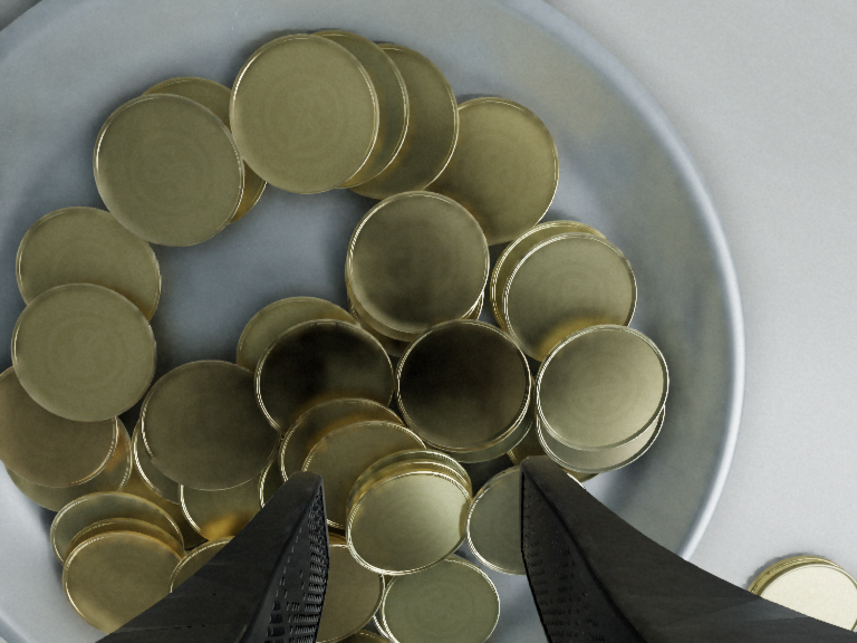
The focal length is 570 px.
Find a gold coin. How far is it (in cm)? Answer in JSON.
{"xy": [56, 342], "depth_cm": 13.6}
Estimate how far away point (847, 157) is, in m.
0.140
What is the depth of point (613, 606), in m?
0.069
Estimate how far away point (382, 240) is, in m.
0.133
